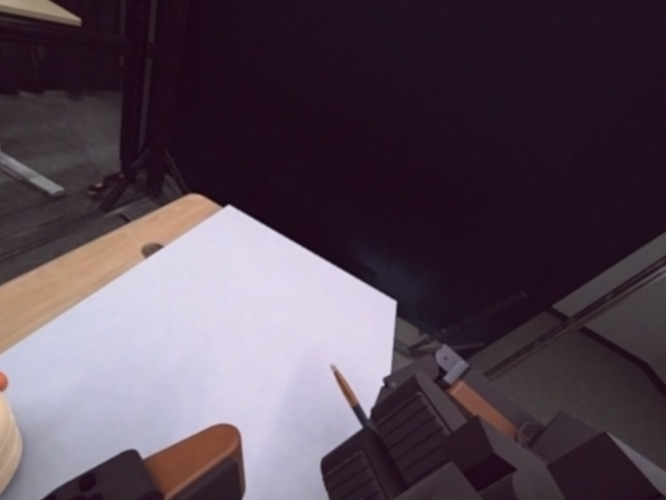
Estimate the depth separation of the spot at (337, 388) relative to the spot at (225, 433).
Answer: Measured from the camera, the spot at (337, 388) sits behind the spot at (225, 433) by 0.387 meters.
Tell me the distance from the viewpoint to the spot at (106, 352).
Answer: The camera's distance to the spot at (106, 352) comes out to 0.347 meters.
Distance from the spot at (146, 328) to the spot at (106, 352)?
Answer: Measured in 3D, the distance from the spot at (106, 352) to the spot at (146, 328) is 0.058 meters.
